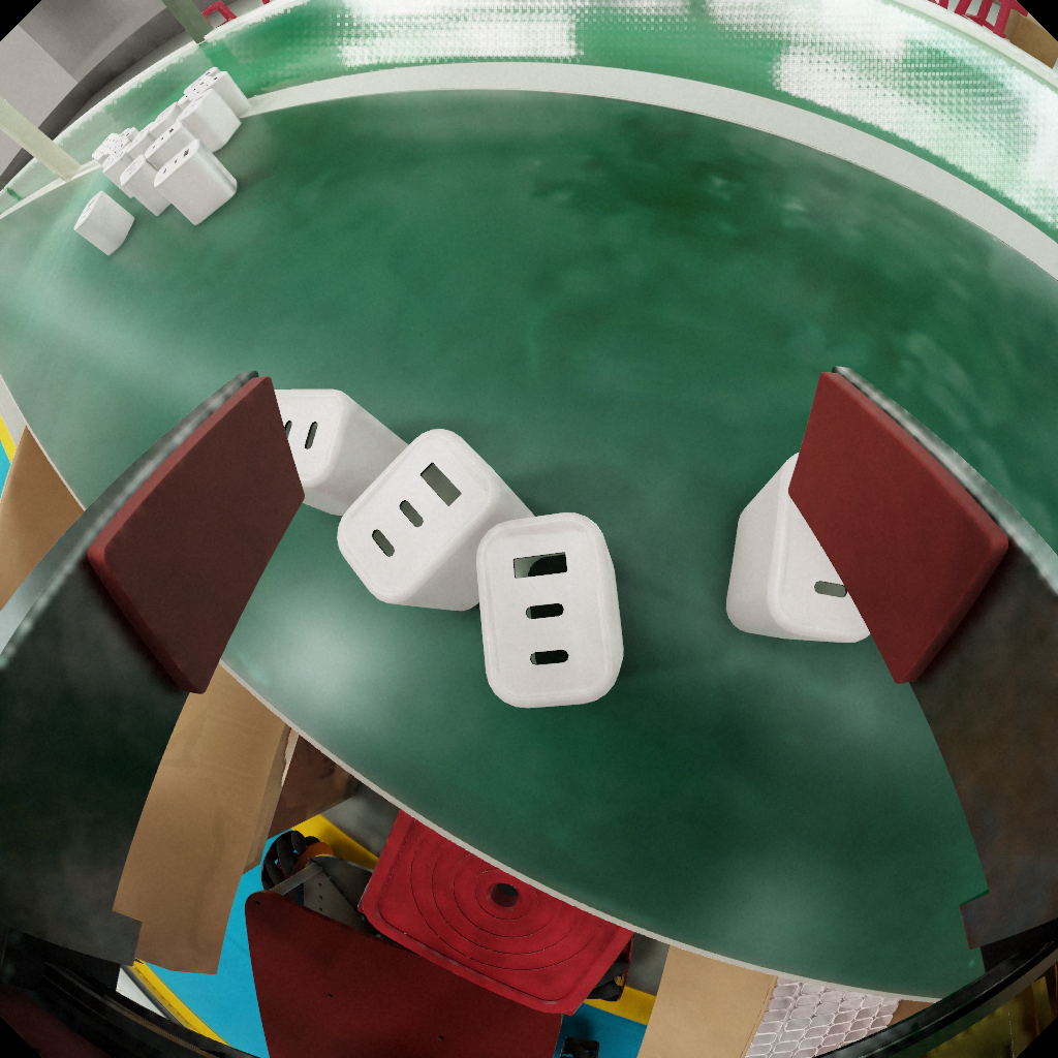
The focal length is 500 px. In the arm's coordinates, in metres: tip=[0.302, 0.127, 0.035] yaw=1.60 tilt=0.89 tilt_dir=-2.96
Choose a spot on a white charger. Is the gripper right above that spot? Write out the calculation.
White charger: pixel (404, 538)
Spot straight below the gripper: (595, 535)
Gap right in the image ≈ -0.042 m
Gap up in the image ≈ -0.009 m
Image right, in the arm's axes = (cos(yaw), sin(yaw)) = (cos(1.60), sin(1.60)) = (-0.029, 1.000)
Image up, in the arm's axes = (-sin(yaw), cos(yaw)) = (-1.000, -0.029)
Move = gap right × image right + gap up × image up = -0.042 × (-0.029, 1.000) + (-0.009) × (-1.000, -0.029) = (0.010, -0.042) m
New position = tip + move = (0.302, 0.127) + (0.010, -0.042) = (0.312, 0.085) m
Length of the move = √(0.010² + (-0.042)²) = 0.043 m
Lined up (within 0.02 m)? 0.043 ≥ 0.02, so no
